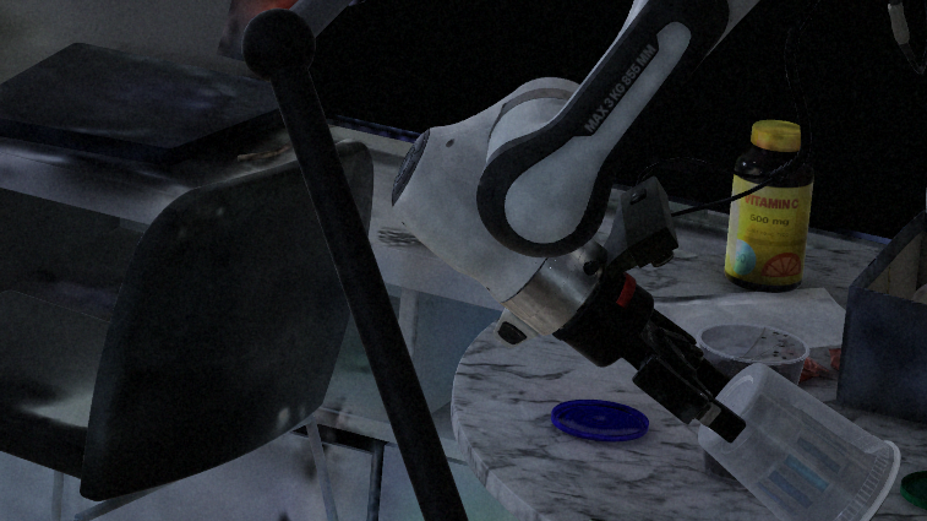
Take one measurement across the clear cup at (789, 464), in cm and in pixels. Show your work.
Real size ≈ 9.7 cm
Edge pixels: (765, 505), (826, 405)
Size in the image = √((826 - 765)² + (505 - 405)²) = 117 px
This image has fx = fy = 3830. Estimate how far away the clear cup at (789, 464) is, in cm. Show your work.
Depth = focal length × real size / size in the image = 3830 × 9.7 / 117 = 317.5 cm
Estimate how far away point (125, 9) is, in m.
4.827
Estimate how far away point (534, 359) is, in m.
3.572
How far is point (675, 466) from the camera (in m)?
3.363
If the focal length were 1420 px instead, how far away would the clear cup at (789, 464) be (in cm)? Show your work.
Depth = focal length × real size / size in the image = 1420 × 9.7 / 117 = 117.7 cm
